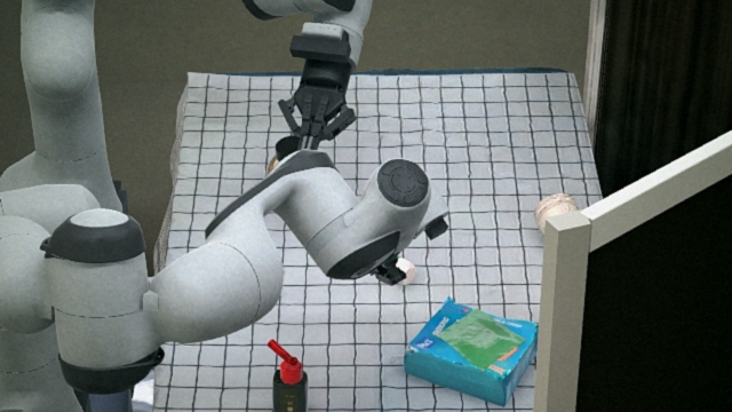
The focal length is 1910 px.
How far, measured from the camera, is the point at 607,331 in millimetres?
1463

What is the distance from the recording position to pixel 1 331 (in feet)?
8.312

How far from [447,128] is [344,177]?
0.229 m

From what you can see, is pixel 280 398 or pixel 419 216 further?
pixel 280 398

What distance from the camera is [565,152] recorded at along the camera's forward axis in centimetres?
323.7

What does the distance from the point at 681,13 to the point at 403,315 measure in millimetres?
956

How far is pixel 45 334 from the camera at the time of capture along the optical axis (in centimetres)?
255.9

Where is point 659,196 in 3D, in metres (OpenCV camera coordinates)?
(0.217, -0.007, 1.415)

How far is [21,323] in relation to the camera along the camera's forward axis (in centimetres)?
223.3

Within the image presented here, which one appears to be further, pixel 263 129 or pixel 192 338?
pixel 263 129

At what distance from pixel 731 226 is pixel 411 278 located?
1.453 metres

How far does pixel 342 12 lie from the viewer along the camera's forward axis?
300.7 centimetres

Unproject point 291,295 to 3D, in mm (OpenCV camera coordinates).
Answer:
(-115, 138, 2931)

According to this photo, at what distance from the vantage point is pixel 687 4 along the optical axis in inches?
136.93

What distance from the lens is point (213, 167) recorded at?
3.209m

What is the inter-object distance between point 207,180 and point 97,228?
1.008m

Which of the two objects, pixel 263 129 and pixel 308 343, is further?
pixel 263 129

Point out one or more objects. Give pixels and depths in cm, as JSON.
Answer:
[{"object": "flat green packet", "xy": [486, 343], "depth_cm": 274.7}, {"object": "blue cracker box", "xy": [501, 383], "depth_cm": 269.5}]
